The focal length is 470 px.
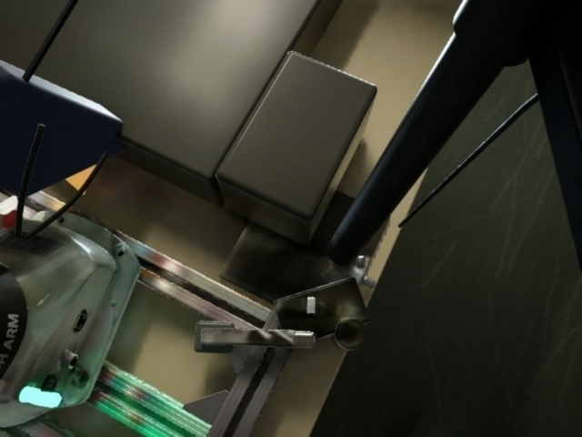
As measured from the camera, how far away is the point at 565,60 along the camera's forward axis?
0.708ft

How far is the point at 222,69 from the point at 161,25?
97 mm

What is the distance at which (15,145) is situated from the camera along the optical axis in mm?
405

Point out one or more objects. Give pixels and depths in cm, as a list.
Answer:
- dark grey box (302, 138): 49.4 cm

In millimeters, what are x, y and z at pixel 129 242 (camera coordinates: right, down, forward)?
(-182, 27, 530)

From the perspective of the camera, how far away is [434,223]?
1595 millimetres

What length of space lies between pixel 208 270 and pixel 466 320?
1161 millimetres

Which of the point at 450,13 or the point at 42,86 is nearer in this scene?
the point at 42,86

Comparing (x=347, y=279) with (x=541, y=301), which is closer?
(x=347, y=279)

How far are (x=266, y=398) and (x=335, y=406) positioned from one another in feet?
3.253

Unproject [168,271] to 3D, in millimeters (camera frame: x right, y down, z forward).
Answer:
(-135, 59, 520)

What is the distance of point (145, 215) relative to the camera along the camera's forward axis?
57.9cm

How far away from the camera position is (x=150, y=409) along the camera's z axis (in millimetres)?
475

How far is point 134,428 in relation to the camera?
470 millimetres

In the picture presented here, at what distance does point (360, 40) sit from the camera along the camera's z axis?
66.4cm

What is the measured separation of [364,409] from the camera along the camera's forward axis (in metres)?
1.386

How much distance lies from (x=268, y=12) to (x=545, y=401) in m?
1.396

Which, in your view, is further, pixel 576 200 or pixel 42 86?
pixel 42 86
